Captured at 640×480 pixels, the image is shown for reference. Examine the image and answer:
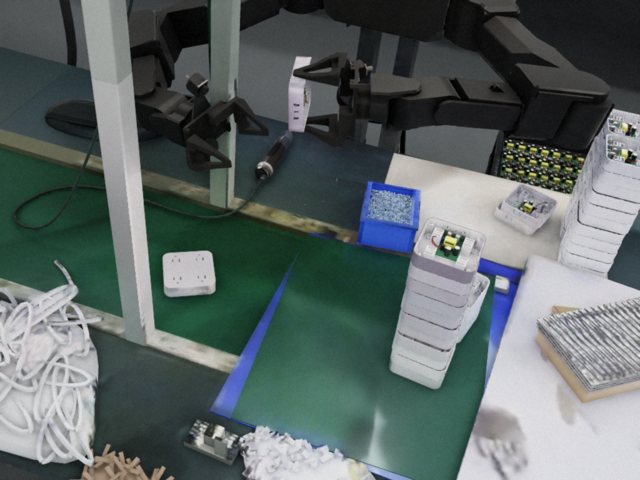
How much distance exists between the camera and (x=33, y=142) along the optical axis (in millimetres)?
1573

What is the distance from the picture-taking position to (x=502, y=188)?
1.623 meters

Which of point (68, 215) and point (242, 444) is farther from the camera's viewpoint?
point (68, 215)

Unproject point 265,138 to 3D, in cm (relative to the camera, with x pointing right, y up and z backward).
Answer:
(-12.9, 24.2, -167.8)

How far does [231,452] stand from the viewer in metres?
1.050

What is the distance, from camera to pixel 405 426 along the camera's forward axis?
1120 millimetres

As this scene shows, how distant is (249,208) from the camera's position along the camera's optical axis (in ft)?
4.858

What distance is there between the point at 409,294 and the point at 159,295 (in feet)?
1.597

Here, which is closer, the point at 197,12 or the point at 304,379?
the point at 304,379

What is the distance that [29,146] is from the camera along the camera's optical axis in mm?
1560

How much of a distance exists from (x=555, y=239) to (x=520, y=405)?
0.481 metres

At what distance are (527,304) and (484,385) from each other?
0.691 feet

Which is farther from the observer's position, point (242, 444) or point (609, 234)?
point (609, 234)

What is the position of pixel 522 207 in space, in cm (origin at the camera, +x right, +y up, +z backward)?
(43.1, 6.9, -150.4)

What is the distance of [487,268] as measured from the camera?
4.648 feet

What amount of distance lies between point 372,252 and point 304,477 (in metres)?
0.516

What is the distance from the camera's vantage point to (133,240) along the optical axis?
3.374 ft

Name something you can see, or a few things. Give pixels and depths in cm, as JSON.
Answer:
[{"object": "stacked ridged flat strips", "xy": [605, 339], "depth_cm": 119.5}, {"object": "white rounded-square box", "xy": [299, 92], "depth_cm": 108.3}, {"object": "blue screw tray", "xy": [400, 234], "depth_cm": 139.7}]
